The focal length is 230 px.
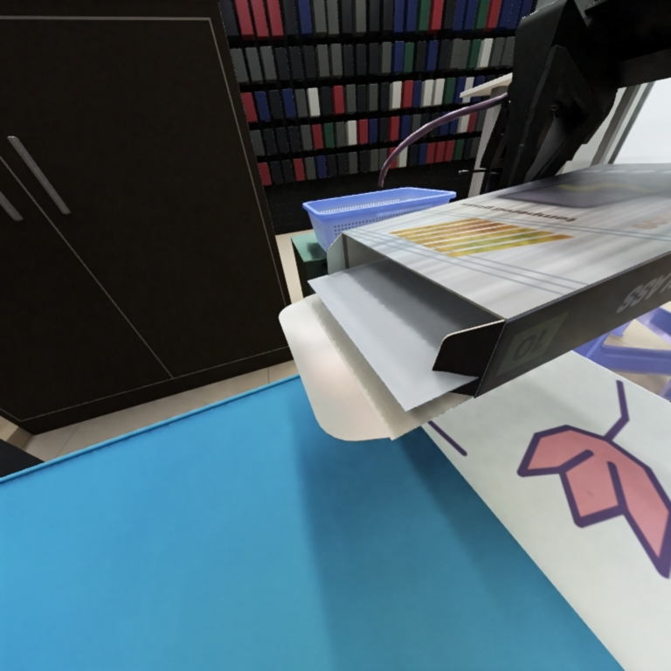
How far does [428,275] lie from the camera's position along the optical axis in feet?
0.20

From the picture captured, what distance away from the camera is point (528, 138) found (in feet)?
0.37

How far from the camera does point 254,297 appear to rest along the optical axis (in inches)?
27.25

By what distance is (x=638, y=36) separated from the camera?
0.335ft

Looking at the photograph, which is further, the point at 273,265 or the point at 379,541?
the point at 273,265

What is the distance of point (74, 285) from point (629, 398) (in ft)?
2.97

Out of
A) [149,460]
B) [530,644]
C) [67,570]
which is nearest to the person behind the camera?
[530,644]

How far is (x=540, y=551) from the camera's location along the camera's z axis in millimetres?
89

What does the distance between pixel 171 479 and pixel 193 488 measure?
16 mm

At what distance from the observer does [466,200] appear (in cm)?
11.6

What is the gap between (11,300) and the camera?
51.8cm

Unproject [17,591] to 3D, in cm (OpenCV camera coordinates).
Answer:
(-13.1, 10.6, 9.4)

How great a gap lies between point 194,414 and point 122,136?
0.61 m

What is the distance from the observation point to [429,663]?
0.07 meters

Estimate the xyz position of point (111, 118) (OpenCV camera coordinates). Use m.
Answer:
(-0.415, -0.402, 0.420)

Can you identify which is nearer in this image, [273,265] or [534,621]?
[534,621]

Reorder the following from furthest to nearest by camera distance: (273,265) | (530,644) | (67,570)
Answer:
(273,265) > (67,570) > (530,644)

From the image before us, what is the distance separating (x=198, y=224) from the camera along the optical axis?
55.0cm

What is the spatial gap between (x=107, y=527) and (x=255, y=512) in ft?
0.24

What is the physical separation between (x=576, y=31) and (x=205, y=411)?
275 millimetres

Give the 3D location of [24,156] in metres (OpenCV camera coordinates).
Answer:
(-0.556, -0.319, 0.404)

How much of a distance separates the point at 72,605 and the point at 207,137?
26.21 inches

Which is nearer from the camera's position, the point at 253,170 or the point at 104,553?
the point at 104,553
